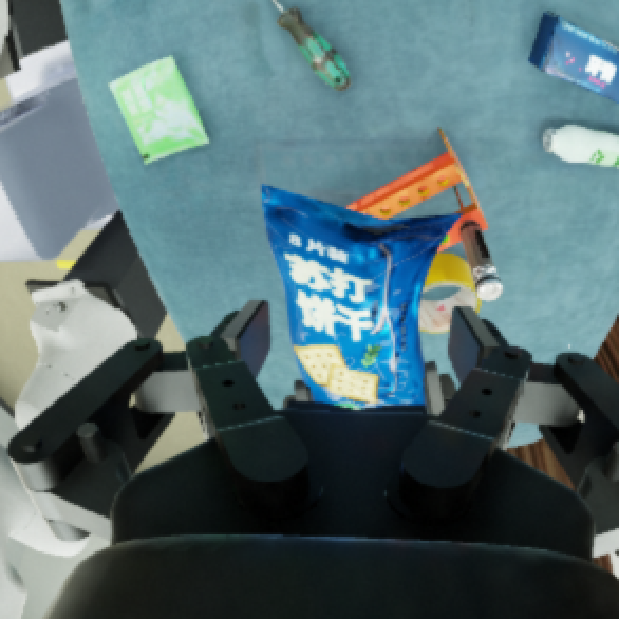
**Question:** what's the real distance the green flat packet near <153, 89> to the dark blue box near <577, 51>
**Answer:** 0.400 m

**Question:** Is the orange rack near <432, 182> in excess of 0.1 m from the lens? (Y/N)
**Answer:** Y

**Question:** How far into the scene is the blue cookie pack near <358, 292>, counting from the camera?
**Answer:** 0.130 m

**Question:** please estimate depth for the green flat packet near <153, 89>
**Answer:** 0.330 m

**Question:** Estimate the true distance between the orange rack near <432, 182> and the blue cookie pack near <358, 292>.
**Answer:** 0.230 m

